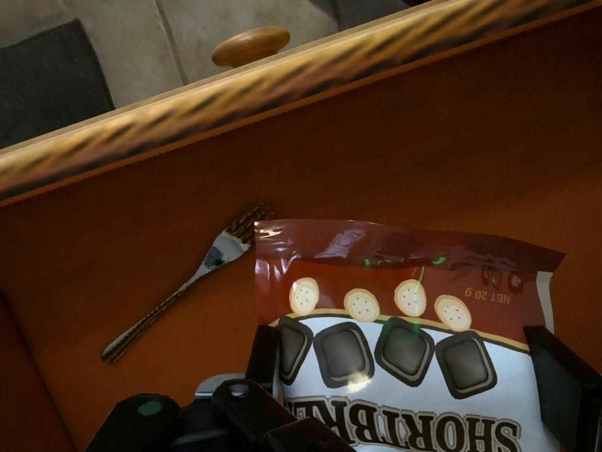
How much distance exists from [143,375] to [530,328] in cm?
31.9

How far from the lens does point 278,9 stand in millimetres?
933

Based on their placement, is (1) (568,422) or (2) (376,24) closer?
(1) (568,422)

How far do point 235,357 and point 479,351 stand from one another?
0.269m

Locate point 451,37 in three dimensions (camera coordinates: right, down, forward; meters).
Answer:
(0.063, -0.079, 0.210)

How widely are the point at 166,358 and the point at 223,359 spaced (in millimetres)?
44

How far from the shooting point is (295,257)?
0.160 m

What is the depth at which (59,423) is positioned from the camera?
397 mm

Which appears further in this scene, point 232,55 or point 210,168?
point 210,168

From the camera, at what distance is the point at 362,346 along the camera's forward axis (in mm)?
141

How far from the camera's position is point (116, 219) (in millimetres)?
365

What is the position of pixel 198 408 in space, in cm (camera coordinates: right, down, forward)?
(-2.3, 4.2, 11.5)

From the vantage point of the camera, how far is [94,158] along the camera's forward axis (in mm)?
223

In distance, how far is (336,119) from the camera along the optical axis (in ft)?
1.135

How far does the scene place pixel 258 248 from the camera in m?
0.163

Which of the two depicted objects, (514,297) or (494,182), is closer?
(514,297)

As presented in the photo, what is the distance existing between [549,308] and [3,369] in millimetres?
360
